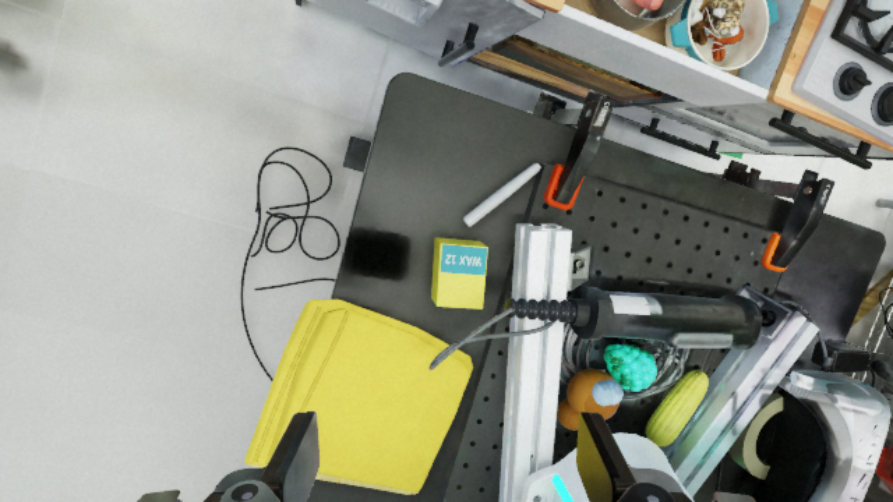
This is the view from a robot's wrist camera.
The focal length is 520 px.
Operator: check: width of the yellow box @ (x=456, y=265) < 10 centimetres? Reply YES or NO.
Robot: YES
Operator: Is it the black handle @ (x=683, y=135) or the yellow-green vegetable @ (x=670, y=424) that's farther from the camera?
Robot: the black handle
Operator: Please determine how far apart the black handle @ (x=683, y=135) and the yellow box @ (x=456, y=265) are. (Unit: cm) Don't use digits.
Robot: ninety-five centimetres
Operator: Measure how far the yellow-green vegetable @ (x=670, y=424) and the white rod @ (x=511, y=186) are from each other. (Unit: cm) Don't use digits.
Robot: thirty centimetres
